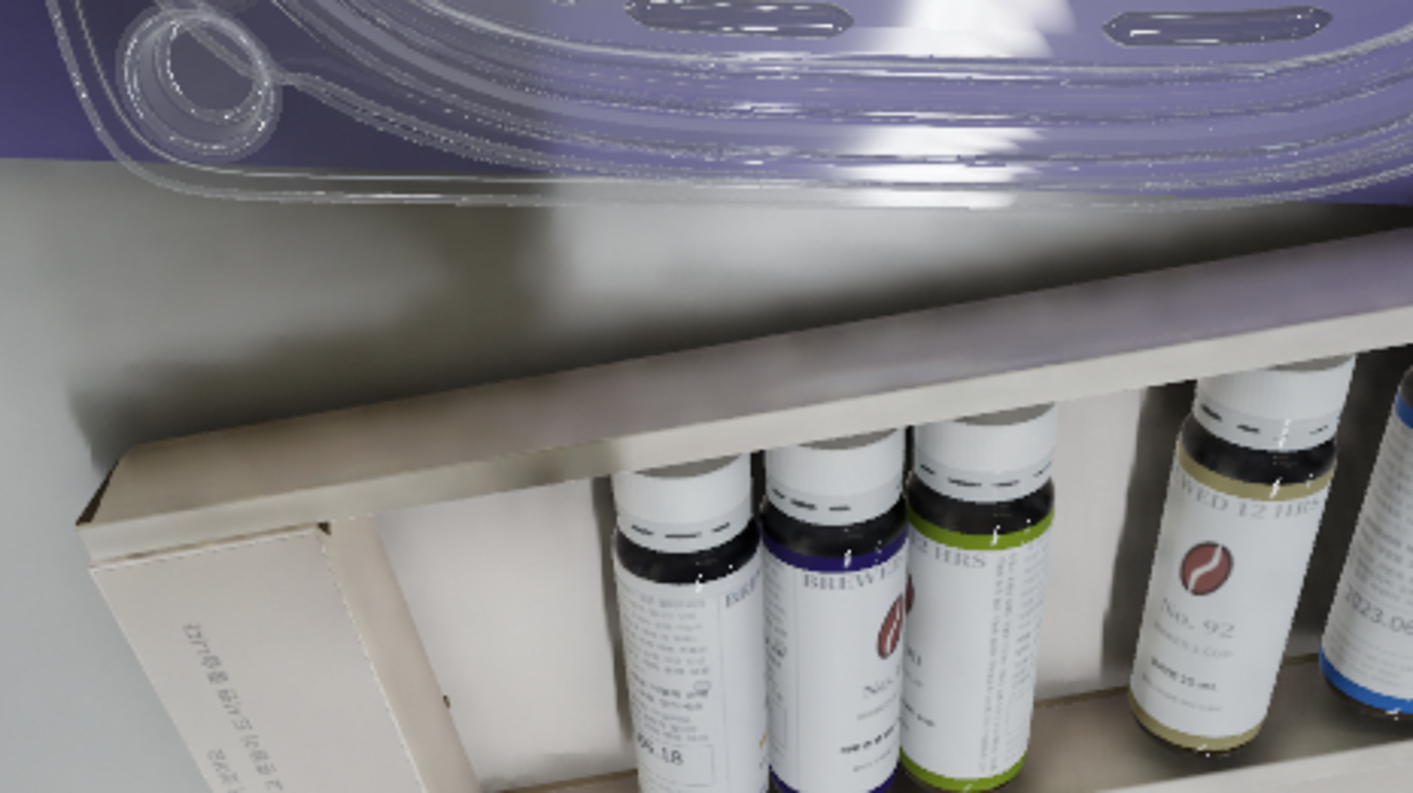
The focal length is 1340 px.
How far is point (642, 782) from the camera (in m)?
0.24
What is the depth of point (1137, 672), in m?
0.24
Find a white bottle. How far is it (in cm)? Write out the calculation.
Location: (718, 603)
Edges: (629, 685), (765, 673)
Apparent size = √((765 − 629)² + (685 − 673)²) = 137 px
Physical size ≈ 2.3 cm
Distance = focal length × physical size / apparent size = 1340 × 2.3 / 137 = 22.5 cm
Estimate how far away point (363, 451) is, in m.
0.20
